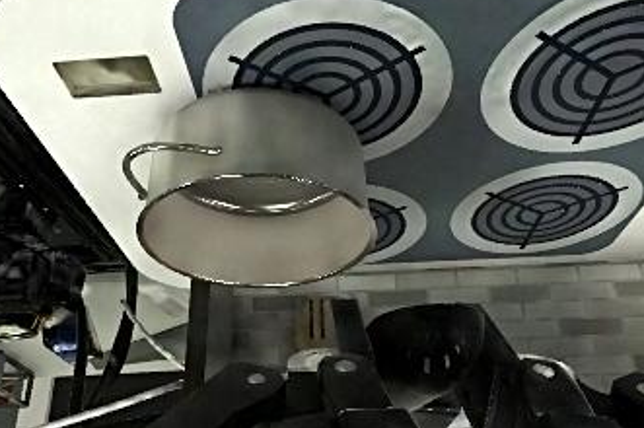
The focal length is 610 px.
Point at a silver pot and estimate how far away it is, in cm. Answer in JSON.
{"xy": [283, 154], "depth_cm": 26.7}
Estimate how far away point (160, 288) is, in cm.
62.0
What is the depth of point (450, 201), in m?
0.39
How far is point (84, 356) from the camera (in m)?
0.46
